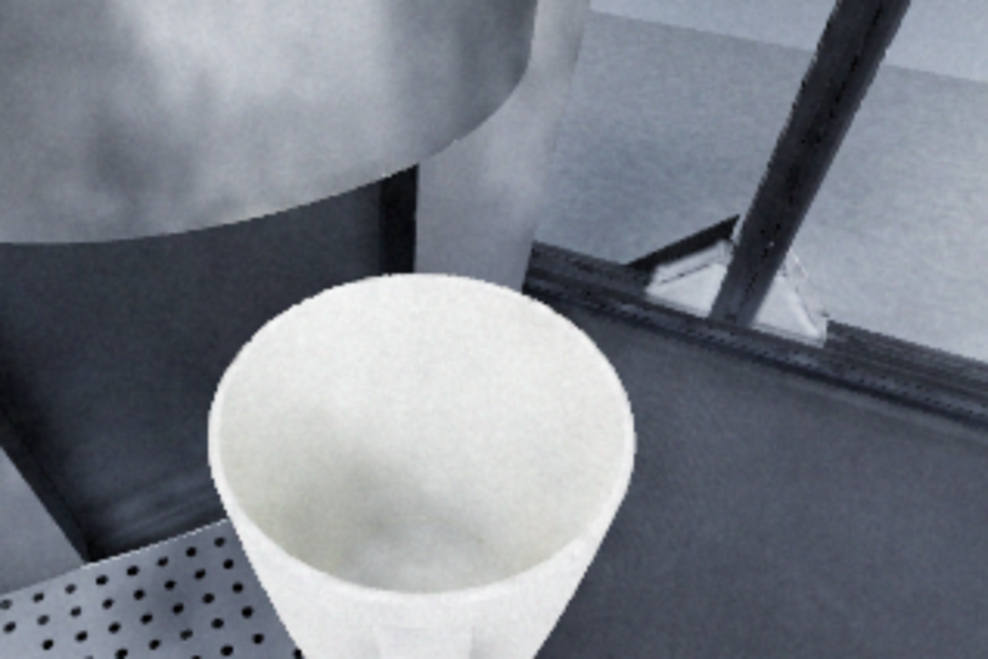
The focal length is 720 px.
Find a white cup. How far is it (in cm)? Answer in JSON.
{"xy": [424, 461], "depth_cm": 20.3}
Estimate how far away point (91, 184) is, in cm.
6.2
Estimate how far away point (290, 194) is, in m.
0.069
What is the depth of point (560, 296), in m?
0.354
